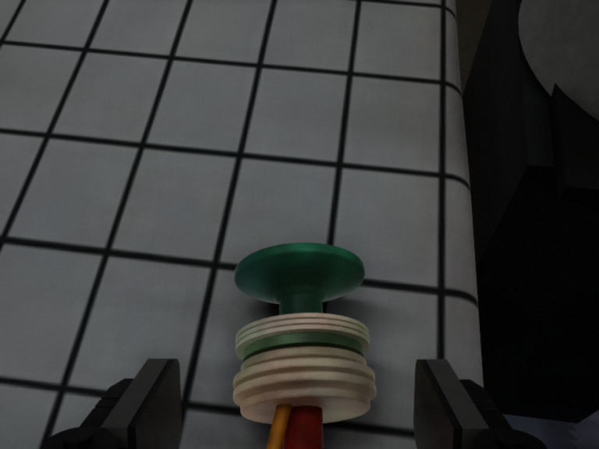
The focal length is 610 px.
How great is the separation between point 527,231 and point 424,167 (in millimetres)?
72

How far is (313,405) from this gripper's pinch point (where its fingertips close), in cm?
1.3

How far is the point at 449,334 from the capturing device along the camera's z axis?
0.197 meters

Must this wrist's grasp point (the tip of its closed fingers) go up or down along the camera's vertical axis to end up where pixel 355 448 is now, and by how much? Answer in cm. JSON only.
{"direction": "down", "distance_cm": 2.3}

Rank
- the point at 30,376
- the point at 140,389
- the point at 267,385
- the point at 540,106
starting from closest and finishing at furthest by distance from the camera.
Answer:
1. the point at 140,389
2. the point at 267,385
3. the point at 30,376
4. the point at 540,106

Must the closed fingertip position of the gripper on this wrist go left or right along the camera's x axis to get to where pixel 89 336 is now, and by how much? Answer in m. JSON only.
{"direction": "left", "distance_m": 0.067}

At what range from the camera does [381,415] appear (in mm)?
184

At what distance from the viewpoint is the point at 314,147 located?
0.237m

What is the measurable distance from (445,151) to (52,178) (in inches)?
5.87

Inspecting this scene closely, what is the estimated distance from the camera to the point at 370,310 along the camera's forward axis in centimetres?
20.2

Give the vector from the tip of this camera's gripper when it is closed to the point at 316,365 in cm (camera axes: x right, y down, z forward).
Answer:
(0.5, -0.7, 0.4)

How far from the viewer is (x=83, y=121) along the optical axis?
24.5 centimetres

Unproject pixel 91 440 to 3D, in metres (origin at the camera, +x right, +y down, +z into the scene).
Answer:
(-0.036, 0.037, 0.106)

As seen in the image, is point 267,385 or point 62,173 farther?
point 62,173

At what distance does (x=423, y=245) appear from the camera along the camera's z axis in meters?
0.214

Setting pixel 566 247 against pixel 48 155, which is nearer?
pixel 48 155

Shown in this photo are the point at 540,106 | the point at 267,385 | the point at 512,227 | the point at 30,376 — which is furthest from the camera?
the point at 512,227

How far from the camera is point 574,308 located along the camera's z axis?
331 millimetres

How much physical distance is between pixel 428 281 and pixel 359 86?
91 millimetres

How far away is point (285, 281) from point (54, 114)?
133 mm

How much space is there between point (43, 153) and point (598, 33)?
21.2cm

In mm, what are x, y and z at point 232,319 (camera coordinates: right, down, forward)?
(-22, 31, 200)

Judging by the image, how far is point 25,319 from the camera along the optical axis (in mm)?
201

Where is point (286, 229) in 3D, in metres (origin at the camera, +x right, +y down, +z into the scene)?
(-0.005, 0.002, 0.218)

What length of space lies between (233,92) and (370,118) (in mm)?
57

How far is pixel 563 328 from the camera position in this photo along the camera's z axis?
1.163ft

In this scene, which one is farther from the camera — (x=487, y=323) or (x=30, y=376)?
(x=487, y=323)
